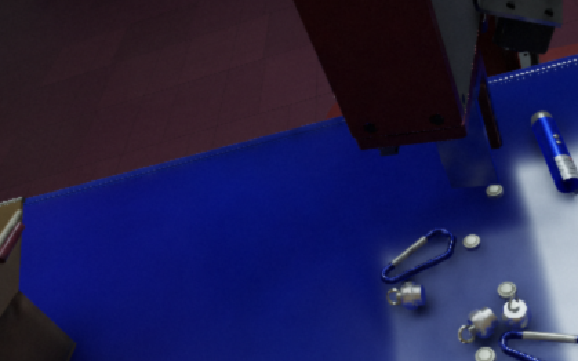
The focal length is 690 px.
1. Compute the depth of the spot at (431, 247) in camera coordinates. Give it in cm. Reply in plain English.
The spot at (431, 247) appears at a camera distance of 35.7cm.
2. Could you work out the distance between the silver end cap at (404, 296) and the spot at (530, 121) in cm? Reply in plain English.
Between the silver end cap at (404, 296) and the spot at (530, 121), the distance is 14.5cm.
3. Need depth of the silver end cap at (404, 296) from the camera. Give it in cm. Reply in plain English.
From where the picture was taken, the silver end cap at (404, 296) is about 32.6cm away.
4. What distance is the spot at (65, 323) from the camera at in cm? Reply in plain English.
From where the picture was taken, the spot at (65, 323) is about 42.9cm away.
